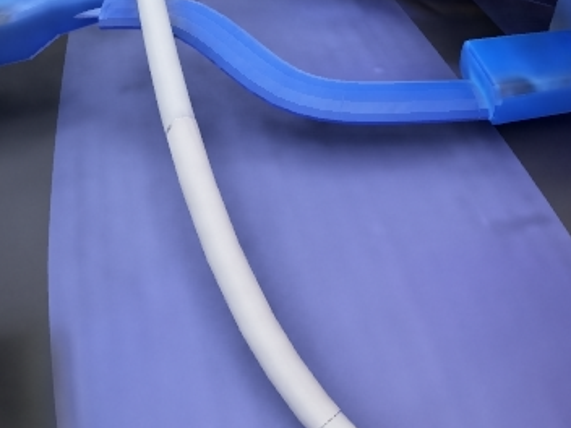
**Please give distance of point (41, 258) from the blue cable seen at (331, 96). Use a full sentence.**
The distance separating point (41, 258) and the blue cable seen at (331, 96) is roughly 45 mm.

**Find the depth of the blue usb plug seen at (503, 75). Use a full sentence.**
The blue usb plug seen at (503, 75) is at a depth of 70 mm.

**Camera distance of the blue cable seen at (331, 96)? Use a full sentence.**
From where the picture was taken, the blue cable seen at (331, 96) is about 73 mm away.

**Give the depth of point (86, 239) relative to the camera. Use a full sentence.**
From the lens, point (86, 239) is about 70 mm away.

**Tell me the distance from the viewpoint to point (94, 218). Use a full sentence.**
From the viewpoint of this photo, point (94, 218) is 72 mm away.

